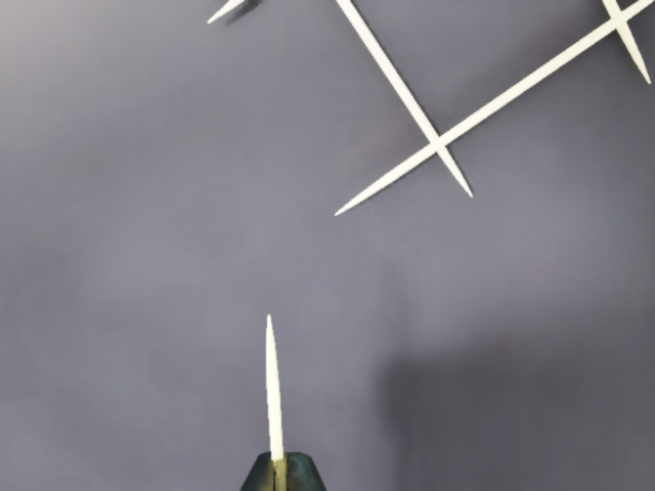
| the point at x=305, y=218 depth from viewpoint | 11.7 centimeters. |
| depth reading for the toothpick seen at x=272, y=380 | 8.6 centimeters. |
| true distance the point at x=469, y=366 to the toothpick seen at x=272, y=380 | 5.8 centimeters. |
| point-to-point distance the point at x=305, y=218–the point at x=584, y=444 | 7.8 centimeters. |
| spatial distance the point at x=520, y=448 to the point at x=473, y=16 | 8.8 centimeters. |
| estimated depth of the point at x=584, y=444 | 14.4 centimeters. |
| line length the point at x=138, y=216 to the point at x=552, y=217 | 7.0 centimeters. |
